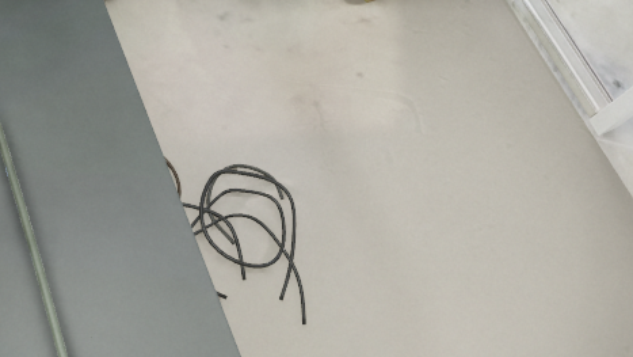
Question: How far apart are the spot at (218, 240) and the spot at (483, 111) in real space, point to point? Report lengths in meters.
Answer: Approx. 0.77 m

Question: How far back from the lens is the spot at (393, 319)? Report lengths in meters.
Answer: Approx. 1.49 m

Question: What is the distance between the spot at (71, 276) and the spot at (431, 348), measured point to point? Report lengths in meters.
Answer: Approx. 1.12 m

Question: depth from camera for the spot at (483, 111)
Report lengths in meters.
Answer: Approx. 1.80 m

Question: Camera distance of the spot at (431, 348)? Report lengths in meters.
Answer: Approx. 1.49 m

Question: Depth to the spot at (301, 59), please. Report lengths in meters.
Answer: Approx. 1.68 m

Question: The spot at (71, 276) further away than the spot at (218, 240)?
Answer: No

